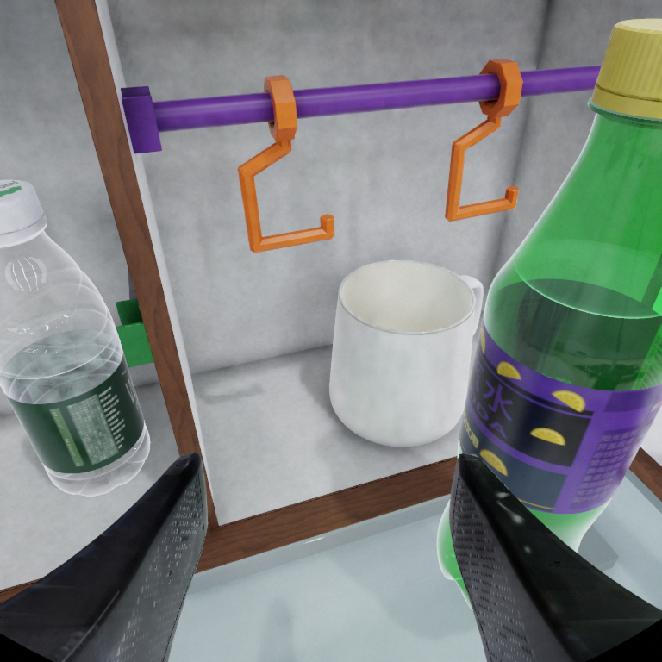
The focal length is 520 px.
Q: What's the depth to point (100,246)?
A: Around 313 millimetres.
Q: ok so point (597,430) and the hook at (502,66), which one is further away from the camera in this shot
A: That's the hook at (502,66).
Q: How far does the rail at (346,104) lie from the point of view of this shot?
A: It's about 207 millimetres away.
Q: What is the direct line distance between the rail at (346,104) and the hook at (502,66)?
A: Around 70 millimetres, point to point.
